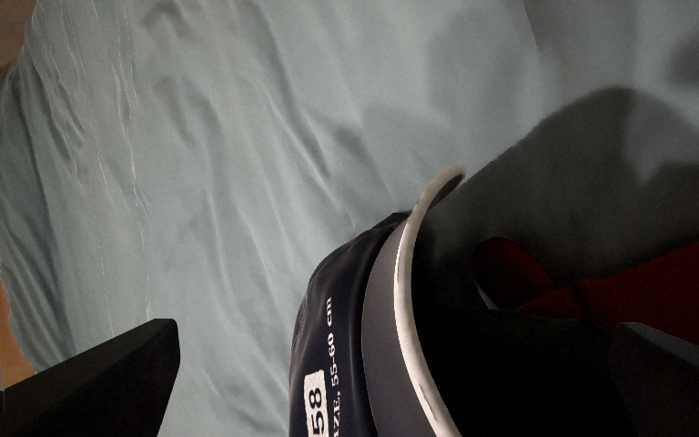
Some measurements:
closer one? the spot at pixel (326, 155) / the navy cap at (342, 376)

The navy cap at (342, 376)

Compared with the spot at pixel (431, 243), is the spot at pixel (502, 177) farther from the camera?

No

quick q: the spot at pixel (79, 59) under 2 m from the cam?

Yes

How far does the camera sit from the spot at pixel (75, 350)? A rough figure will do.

1.15 m

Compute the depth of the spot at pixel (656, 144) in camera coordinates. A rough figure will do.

0.18 m

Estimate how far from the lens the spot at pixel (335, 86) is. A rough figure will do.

0.32 m

